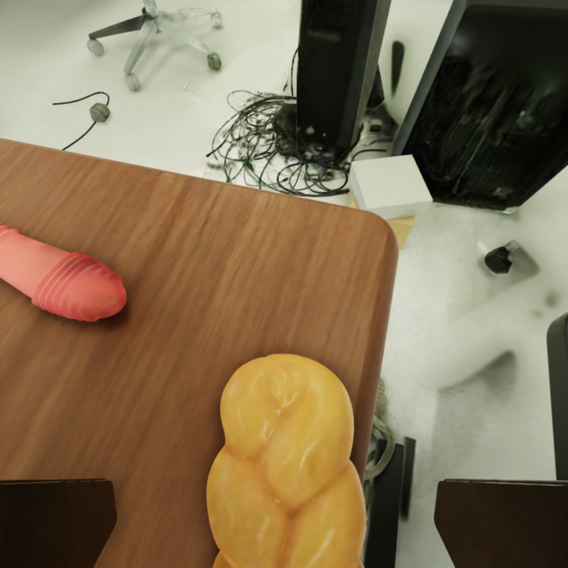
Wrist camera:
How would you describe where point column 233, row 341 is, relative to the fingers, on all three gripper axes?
Left: 2 cm, up: 2 cm, forward: 5 cm
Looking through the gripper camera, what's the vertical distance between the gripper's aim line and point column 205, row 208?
Up: 6 cm
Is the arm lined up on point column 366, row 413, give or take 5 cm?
Yes
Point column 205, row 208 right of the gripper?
No
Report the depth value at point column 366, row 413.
11 cm
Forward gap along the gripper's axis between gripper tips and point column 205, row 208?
9 cm
